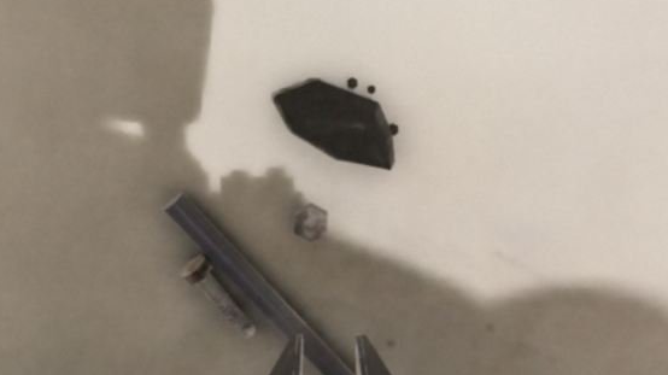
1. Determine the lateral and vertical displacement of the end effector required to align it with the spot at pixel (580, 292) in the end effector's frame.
8.8 cm right; 2.2 cm down.
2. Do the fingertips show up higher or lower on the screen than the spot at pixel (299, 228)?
Lower.
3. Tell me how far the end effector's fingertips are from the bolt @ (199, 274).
6.5 cm.
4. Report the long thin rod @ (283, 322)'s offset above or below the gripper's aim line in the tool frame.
2.9 cm down.
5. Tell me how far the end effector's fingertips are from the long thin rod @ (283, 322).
6.0 cm.
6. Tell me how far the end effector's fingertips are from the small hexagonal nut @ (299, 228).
5.5 cm.
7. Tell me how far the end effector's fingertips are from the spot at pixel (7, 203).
12.1 cm.
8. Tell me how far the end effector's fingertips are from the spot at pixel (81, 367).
12.1 cm.
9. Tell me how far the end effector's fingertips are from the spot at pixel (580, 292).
10.8 cm.
